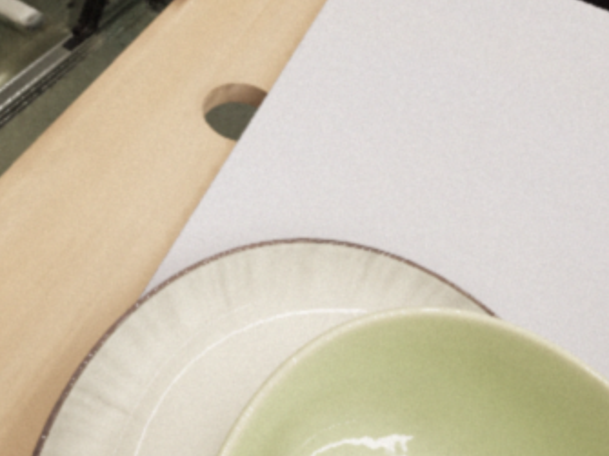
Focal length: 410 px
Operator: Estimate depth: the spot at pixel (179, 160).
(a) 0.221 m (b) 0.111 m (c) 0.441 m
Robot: (a)
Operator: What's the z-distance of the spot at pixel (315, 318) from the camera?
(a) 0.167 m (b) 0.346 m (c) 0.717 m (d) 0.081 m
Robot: (a)
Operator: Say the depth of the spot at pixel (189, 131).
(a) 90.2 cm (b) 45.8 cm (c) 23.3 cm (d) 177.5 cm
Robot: (c)
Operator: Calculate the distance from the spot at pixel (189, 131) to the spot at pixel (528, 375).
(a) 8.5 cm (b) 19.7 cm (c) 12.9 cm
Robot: (b)
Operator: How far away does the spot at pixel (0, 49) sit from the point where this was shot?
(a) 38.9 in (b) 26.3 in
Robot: (a)
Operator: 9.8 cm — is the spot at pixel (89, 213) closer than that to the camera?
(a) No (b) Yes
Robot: (a)
